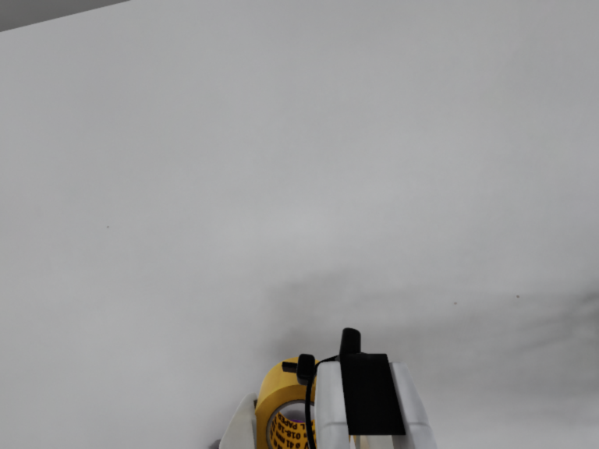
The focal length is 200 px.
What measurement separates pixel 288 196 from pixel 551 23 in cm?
21.2

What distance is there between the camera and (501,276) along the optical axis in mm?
138

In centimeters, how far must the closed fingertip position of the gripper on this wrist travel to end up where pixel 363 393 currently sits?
7.5

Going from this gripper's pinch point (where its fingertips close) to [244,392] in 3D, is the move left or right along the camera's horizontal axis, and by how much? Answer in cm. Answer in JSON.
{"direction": "left", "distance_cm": 4.6}

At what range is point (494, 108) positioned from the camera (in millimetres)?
136

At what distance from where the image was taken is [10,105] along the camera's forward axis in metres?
0.138

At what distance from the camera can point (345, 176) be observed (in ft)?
0.451

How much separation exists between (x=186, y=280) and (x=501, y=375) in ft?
0.749

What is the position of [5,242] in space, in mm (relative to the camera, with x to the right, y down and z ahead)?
(-205, 13, 140)

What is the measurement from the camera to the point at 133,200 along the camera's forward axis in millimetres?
139

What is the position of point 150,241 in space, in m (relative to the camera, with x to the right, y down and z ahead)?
(-0.103, 0.012, 0.139)

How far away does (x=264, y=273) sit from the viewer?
139mm

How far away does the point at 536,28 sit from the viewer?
0.135m

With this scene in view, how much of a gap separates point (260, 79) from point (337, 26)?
2.48 inches

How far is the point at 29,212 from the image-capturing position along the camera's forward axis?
139 mm

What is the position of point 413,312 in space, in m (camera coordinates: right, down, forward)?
(0.079, 0.061, 0.139)

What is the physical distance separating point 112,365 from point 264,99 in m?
0.213

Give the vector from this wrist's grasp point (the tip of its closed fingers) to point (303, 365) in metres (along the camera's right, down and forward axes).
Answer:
(-0.006, -0.047, -0.046)

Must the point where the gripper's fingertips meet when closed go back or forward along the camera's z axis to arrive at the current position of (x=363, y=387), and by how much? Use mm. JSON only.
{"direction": "back", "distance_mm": 56}

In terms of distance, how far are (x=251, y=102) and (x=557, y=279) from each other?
242 millimetres

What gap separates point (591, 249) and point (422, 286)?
118mm

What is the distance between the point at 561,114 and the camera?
13.6cm
